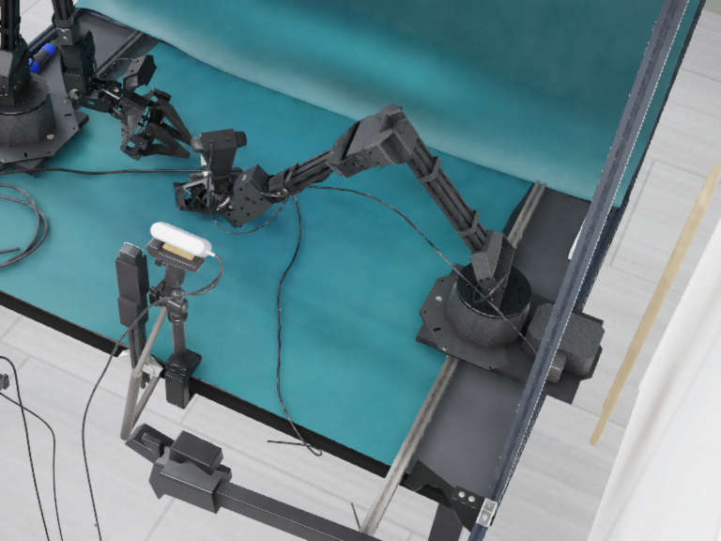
(1) Looking at this photo, is the point at (316, 532) or the coiled dark grey cable at pixel (15, 258) farther from where the picture was taken?
Solution: the coiled dark grey cable at pixel (15, 258)
(2) camera distance: the point at (501, 429) less than the point at (202, 81)?
Solution: yes
(3) Does the point at (100, 113) sit beyond the 4 m mark from the camera?
Solution: no
(4) Work out which of the point at (262, 115) and the point at (397, 109) is closer to the camera.
Solution: the point at (397, 109)
